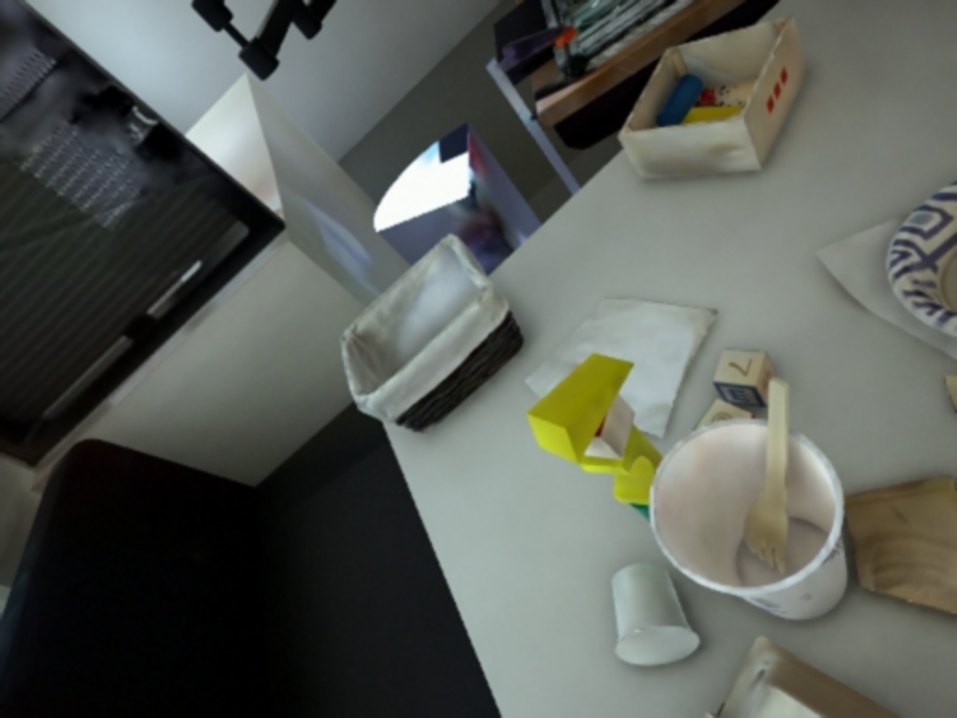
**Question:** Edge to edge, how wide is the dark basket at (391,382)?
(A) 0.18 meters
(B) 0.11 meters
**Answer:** (A)

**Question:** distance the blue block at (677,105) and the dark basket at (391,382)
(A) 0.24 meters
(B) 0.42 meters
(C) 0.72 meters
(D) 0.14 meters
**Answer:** (B)

